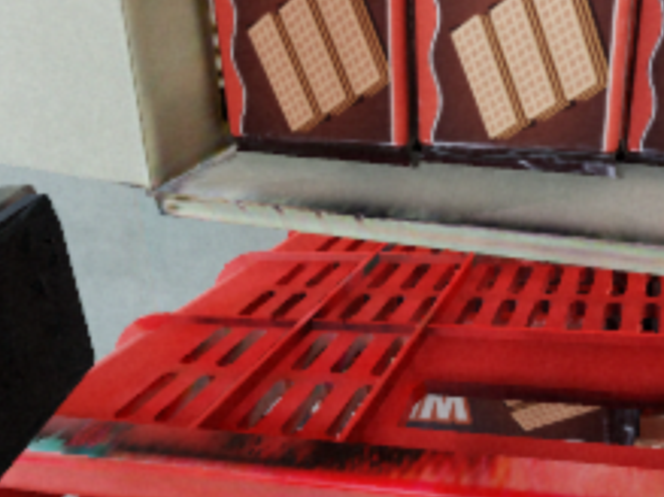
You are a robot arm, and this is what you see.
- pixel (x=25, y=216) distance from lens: 9 centimetres
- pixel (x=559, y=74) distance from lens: 32 centimetres
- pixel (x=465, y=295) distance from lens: 33 centimetres
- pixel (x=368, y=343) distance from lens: 31 centimetres
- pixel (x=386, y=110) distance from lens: 34 centimetres
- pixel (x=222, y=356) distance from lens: 31 centimetres
